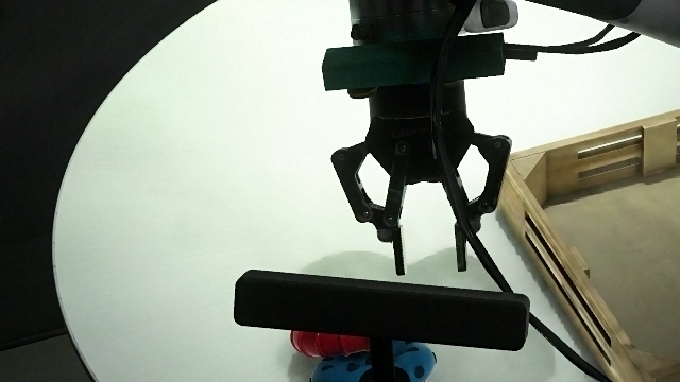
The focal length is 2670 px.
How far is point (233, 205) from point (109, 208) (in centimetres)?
10.6

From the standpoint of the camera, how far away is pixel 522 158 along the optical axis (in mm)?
2224

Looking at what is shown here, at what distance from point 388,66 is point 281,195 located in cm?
34.4

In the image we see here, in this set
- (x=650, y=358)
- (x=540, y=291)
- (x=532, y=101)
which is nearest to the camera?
(x=650, y=358)

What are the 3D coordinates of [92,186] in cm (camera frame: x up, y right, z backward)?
(0.4, -21.4, -231.6)

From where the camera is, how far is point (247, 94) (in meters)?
2.41

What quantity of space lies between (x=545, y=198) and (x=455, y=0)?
1.293 feet

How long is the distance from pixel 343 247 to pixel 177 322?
0.16 m

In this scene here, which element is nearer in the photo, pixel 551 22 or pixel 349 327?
pixel 349 327

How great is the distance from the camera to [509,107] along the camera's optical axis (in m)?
2.37

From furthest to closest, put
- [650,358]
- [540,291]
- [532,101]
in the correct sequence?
[532,101] → [540,291] → [650,358]

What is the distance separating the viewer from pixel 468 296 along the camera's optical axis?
62.14 inches

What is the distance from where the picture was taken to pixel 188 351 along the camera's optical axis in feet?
7.02

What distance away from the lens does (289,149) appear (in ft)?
7.68

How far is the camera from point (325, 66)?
1975 millimetres

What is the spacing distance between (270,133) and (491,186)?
1.152ft

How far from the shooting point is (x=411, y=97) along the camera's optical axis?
2.04m

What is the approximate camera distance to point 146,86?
2.43 metres

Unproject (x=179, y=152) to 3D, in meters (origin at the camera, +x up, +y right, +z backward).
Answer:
(0.034, -0.141, -2.347)

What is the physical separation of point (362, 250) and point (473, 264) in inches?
3.71

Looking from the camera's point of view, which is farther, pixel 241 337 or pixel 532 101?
pixel 532 101

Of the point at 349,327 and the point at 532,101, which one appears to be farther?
the point at 532,101

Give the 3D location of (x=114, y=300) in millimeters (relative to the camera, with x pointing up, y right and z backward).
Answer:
(-90, -185, -2195)
